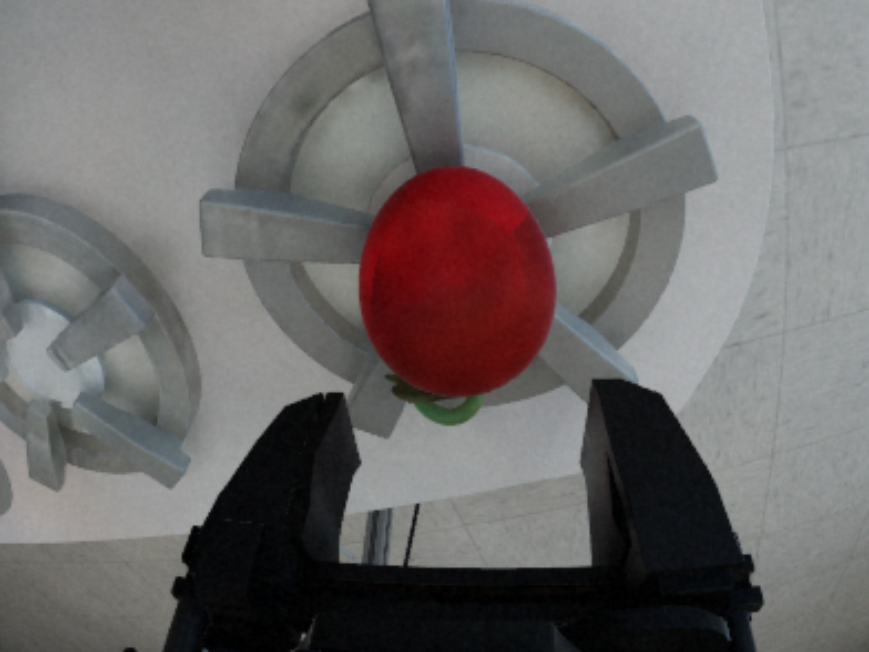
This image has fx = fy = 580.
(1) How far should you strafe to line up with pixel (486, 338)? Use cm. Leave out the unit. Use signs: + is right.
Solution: +0.4
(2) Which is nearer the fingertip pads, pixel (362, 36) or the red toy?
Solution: red toy
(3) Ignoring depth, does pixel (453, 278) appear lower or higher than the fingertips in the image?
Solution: higher
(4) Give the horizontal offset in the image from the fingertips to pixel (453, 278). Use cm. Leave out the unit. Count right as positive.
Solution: -0.2
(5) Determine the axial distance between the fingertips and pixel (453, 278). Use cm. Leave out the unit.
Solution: 1.5
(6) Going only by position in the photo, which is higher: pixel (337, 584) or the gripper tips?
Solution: the gripper tips
